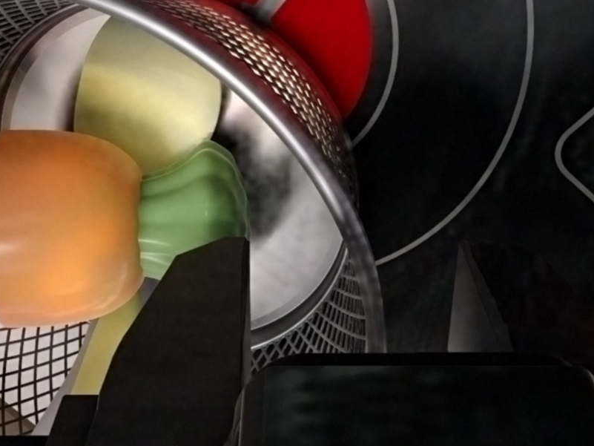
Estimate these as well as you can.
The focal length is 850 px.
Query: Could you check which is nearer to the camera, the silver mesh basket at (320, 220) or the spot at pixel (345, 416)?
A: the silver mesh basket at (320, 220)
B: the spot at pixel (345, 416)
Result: B
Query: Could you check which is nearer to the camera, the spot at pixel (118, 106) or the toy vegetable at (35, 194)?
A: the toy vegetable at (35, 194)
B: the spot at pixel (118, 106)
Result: A
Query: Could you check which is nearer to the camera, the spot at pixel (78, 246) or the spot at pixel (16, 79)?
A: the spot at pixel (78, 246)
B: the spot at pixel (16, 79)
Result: A
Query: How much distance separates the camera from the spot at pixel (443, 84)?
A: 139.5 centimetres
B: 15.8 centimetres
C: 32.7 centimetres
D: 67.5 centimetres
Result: B
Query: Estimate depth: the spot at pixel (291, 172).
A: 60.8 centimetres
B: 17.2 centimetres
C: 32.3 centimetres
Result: B
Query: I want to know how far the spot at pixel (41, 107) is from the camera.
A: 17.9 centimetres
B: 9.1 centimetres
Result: A
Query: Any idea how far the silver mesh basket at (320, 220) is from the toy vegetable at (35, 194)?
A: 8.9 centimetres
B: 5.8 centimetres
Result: B
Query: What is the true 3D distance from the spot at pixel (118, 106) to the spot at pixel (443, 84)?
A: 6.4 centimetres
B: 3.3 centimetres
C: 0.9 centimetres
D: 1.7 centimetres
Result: A
